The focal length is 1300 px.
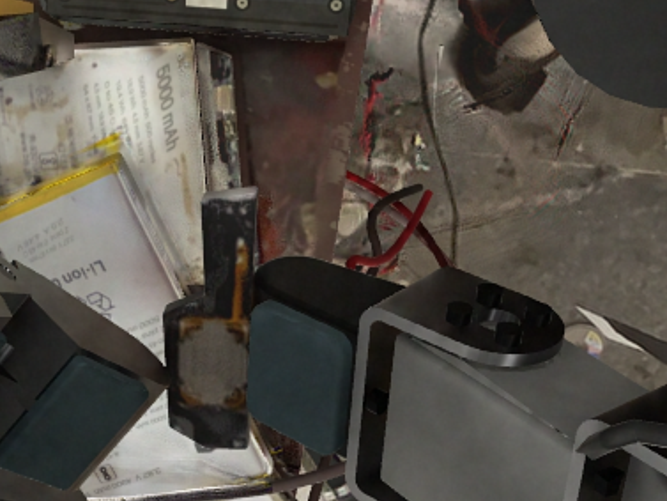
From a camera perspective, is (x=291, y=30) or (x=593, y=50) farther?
(x=593, y=50)

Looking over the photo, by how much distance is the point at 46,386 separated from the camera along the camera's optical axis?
19.4 centimetres

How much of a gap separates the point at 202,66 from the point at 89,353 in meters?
0.123

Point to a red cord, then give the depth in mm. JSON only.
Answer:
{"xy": [397, 245], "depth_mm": 472}

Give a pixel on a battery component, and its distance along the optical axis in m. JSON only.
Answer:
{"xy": [46, 43], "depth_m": 0.297}

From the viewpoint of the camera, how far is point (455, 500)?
0.191 meters

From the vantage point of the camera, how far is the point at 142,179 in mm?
312

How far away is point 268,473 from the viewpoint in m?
0.341

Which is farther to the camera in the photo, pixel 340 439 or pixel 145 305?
pixel 145 305

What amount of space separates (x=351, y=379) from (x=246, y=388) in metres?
0.026

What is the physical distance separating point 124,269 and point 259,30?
6.8 cm

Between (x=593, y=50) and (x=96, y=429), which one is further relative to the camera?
(x=593, y=50)

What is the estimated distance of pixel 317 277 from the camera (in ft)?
0.687

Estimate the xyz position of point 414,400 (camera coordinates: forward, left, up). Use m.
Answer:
(0.193, -0.012, -0.022)

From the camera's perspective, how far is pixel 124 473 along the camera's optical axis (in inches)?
13.40

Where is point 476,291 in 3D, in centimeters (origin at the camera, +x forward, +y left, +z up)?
(19.5, -2.1, -0.6)

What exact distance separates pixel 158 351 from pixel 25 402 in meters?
0.129

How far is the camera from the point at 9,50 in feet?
0.972

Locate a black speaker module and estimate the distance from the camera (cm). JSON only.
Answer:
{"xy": [222, 420], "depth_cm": 22.1}

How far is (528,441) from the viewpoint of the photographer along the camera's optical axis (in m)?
0.176
